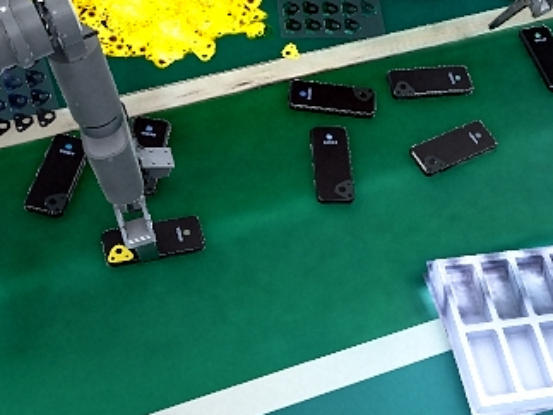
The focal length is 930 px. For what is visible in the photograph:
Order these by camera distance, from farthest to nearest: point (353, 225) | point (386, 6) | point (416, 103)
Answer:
1. point (386, 6)
2. point (416, 103)
3. point (353, 225)

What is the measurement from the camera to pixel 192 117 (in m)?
1.186

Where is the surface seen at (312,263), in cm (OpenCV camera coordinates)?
(4.2, 6.5, 108.9)

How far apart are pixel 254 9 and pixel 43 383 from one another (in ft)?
1.946

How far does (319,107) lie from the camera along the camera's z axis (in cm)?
120.3

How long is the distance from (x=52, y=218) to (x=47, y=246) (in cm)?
3.7

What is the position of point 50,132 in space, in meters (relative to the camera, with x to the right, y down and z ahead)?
(-0.277, -0.092, 1.148)

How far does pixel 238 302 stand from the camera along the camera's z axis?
3.455ft

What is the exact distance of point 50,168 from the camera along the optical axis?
3.652 ft

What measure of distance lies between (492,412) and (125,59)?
2.089 ft

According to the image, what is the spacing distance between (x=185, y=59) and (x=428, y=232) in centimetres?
39.4

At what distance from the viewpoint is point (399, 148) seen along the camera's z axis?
1.192m

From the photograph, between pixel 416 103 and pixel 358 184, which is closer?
pixel 358 184

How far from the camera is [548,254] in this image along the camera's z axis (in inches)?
42.75

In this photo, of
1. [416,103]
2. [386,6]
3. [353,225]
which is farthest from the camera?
[386,6]

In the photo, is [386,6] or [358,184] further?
[386,6]

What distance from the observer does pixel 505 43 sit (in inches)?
51.54

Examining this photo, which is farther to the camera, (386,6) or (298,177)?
(386,6)

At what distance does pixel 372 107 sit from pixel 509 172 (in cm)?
19.4

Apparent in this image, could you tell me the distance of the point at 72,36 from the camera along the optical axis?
0.775 meters

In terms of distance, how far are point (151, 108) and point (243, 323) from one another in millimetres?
315

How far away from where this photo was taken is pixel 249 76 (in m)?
1.227

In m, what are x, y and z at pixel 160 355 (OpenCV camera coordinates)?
(-0.125, 0.159, 1.010)
